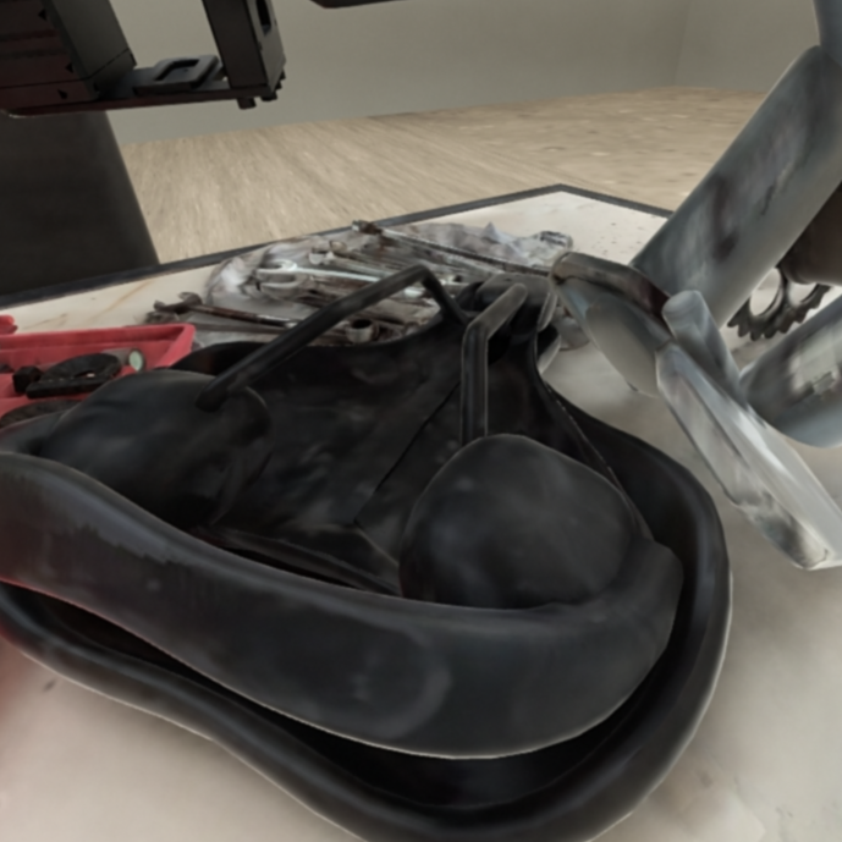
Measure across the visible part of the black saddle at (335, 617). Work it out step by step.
Physical span ≈ 14.2 cm
Edges: (117, 701), (697, 479)
Span in pixels = sqrt((697 - 117)^2 + (701 - 479)^2) = 621 px
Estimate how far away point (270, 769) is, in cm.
10.1
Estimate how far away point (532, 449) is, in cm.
12.0
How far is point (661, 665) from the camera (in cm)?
10.7
